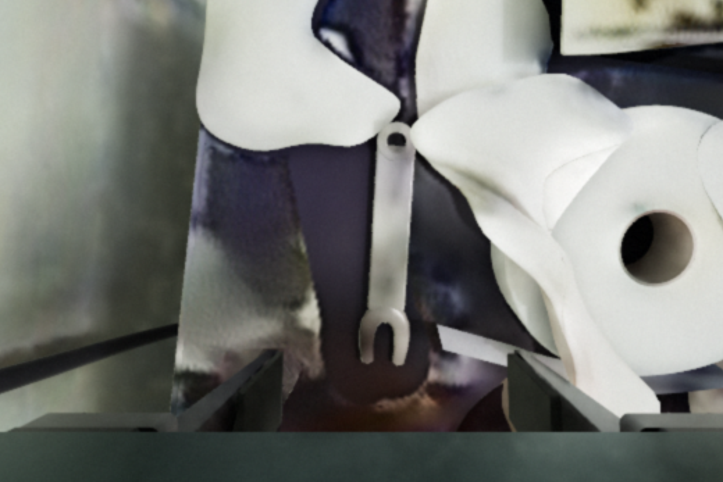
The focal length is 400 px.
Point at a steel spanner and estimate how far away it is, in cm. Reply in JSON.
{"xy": [394, 235], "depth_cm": 20.8}
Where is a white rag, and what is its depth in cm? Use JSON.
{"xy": [245, 68], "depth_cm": 19.2}
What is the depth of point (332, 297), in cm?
21.6
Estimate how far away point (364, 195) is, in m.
0.211
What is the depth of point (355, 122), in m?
0.200
